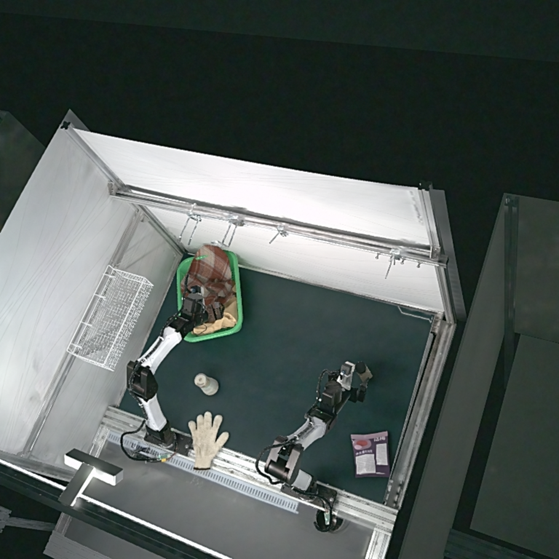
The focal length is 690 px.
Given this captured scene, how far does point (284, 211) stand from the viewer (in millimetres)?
2244

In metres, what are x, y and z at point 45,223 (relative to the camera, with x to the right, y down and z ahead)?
(-0.777, -0.187, 2.297)

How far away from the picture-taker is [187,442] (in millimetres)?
2660

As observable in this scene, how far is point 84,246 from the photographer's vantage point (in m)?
2.50

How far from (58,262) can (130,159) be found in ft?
1.45

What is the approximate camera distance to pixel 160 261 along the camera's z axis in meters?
2.96

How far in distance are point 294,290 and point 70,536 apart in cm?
129.4

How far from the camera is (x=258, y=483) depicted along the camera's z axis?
2.54 m

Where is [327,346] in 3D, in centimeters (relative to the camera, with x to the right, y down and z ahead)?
(18.8, 25.8, 268.2)

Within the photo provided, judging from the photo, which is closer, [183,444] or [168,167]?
[168,167]

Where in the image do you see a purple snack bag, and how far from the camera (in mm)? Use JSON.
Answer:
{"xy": [365, 462], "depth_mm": 2433}

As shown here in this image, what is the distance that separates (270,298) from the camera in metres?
2.84

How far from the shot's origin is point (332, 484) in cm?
246.9

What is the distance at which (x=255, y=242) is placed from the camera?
2.64 meters

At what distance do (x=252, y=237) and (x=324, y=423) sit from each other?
0.76 metres

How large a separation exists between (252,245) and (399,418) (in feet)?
2.81

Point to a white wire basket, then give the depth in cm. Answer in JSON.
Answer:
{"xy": [86, 359], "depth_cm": 254.7}

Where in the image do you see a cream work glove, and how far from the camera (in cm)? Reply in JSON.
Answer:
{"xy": [201, 435], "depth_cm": 266.8}

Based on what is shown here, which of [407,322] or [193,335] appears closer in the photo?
[407,322]

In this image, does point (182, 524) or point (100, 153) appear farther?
point (182, 524)
